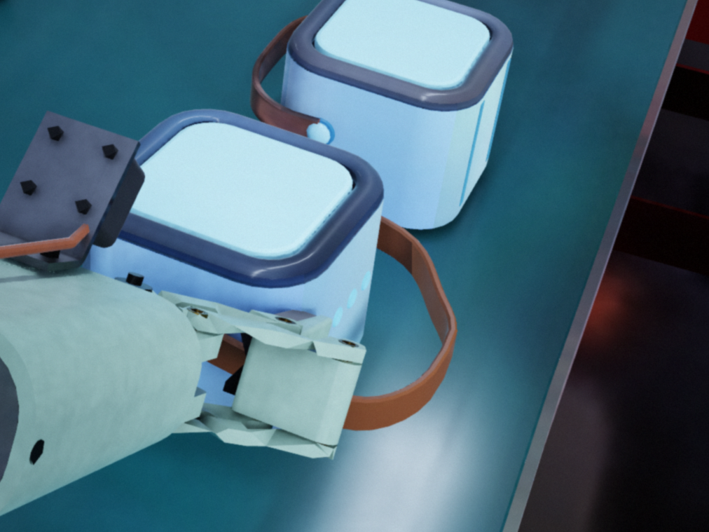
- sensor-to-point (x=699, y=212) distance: 199.9 cm
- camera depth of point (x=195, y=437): 53.3 cm
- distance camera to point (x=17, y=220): 37.5 cm
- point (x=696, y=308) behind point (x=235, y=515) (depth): 132.9 cm
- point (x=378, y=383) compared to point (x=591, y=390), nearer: Point (x=378, y=383)
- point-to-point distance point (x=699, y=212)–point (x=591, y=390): 42.0 cm
